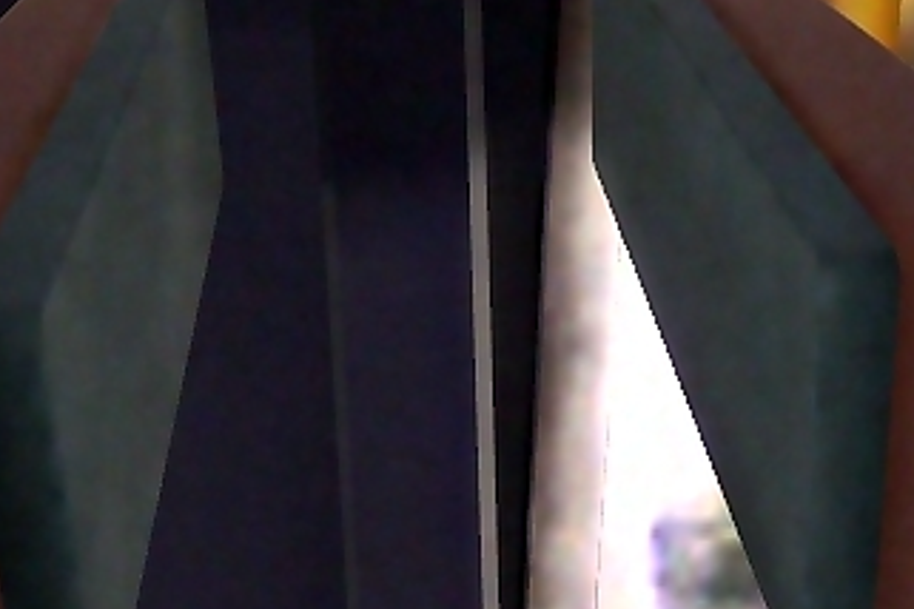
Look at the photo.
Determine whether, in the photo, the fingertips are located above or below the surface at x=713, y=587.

above

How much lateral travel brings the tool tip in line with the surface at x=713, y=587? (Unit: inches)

right: 1.1in

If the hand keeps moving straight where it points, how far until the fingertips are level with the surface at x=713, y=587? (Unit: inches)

roughly 0.3in

